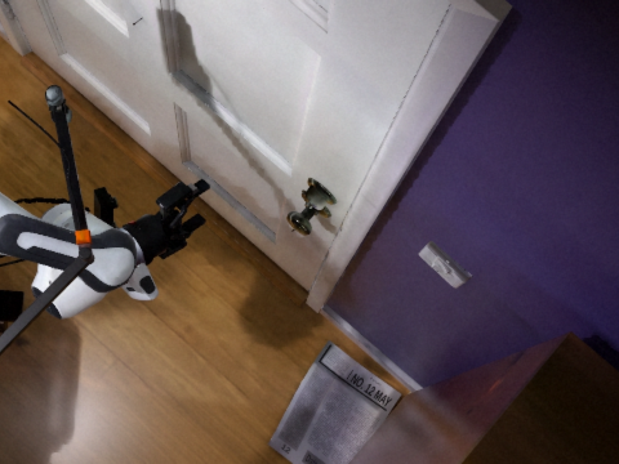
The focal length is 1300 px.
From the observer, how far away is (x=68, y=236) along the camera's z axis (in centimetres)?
189.2

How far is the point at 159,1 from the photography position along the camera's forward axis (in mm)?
1926

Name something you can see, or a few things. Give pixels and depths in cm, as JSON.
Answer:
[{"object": "papers", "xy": [356, 404], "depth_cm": 310.1}]

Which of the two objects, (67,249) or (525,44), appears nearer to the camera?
(525,44)

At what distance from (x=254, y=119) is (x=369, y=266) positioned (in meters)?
0.383

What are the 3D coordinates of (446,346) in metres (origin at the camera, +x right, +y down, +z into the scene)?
(0.261, 0.217, 2.468)

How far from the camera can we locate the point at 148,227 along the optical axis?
2133 mm

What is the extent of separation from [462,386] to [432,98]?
99.2 cm

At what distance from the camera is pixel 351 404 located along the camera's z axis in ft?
10.171

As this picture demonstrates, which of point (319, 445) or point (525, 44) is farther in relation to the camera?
point (319, 445)

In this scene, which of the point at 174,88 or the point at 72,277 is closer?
the point at 72,277

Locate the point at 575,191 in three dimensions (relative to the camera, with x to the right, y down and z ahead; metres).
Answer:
(0.274, -0.042, 1.344)

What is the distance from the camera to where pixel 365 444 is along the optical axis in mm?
3073

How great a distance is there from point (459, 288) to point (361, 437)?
1141mm

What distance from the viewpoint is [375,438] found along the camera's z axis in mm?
2937

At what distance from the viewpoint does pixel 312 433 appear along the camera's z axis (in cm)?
308.5

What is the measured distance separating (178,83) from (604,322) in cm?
96.2

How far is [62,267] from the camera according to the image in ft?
6.241
